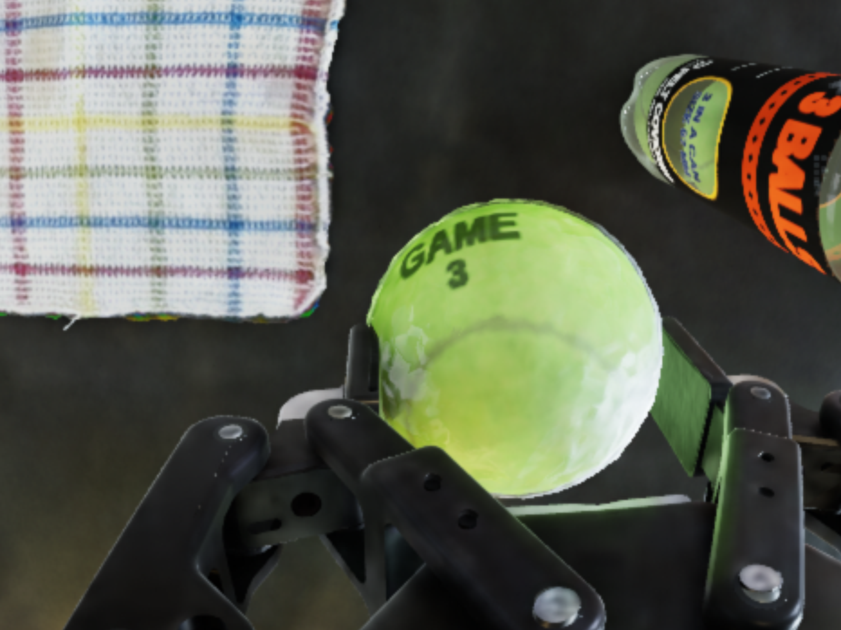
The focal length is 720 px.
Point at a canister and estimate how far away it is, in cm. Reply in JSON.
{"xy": [787, 147], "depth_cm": 21.4}
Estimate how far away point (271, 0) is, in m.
0.341
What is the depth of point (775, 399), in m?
0.120
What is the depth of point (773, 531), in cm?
8.1
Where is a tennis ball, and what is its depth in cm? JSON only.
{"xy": [545, 383], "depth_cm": 13.2}
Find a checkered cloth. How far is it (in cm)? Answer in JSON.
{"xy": [74, 120], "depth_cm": 35.5}
